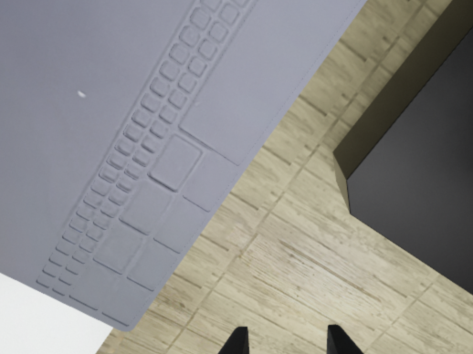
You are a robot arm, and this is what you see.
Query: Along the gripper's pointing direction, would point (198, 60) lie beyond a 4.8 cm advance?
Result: yes
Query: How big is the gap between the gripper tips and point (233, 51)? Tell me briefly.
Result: The distance from the fingertips to point (233, 51) is 13.4 cm.
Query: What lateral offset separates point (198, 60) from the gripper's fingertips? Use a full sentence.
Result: With respect to the gripper tips, the lateral displacement of point (198, 60) is 4.0 cm left.
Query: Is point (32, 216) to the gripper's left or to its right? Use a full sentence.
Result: The side of the gripper that point (32, 216) is on is the left.
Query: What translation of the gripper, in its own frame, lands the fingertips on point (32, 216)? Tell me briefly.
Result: It's 13.8 cm left, 1.6 cm down and 11.0 cm forward.
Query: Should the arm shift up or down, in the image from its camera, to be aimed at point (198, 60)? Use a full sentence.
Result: In my own camera frame, to point at point (198, 60) I have to go up.
